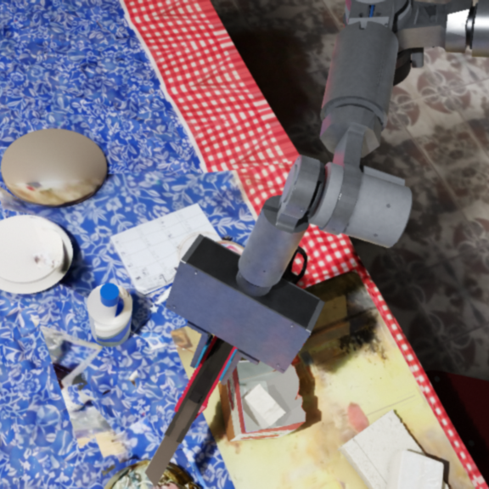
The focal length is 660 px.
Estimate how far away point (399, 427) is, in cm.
93.1
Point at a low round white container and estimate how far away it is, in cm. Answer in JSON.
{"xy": [14, 261], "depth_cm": 94.7}
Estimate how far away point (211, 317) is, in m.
0.672
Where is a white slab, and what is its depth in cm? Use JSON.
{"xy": [388, 436], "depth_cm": 92.2}
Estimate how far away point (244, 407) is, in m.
0.904
